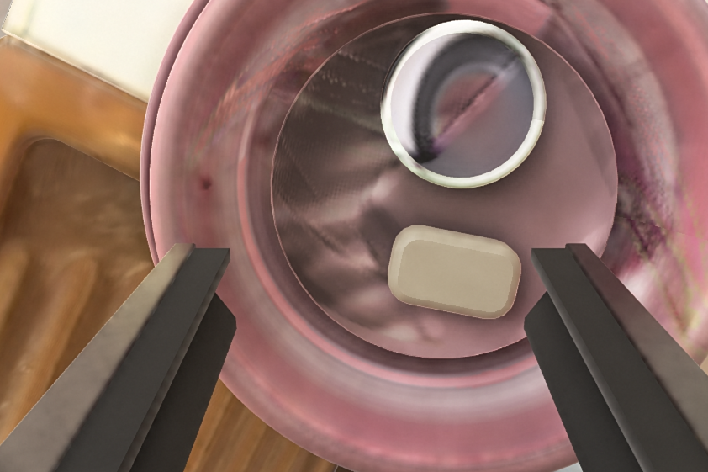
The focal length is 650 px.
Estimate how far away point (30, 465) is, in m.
0.08
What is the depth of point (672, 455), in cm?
8.1
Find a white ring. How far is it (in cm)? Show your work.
Location: (488, 88)
Endpoints: (425, 179), (501, 28)
Size in pixels = sqrt((501 - 425)^2 + (179 - 28)^2) = 169 px
True size ≈ 4.8 cm
Distance = focal length * true size / size in pixels = 650 * 4.8 / 169 = 18.5 cm
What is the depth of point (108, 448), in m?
0.08
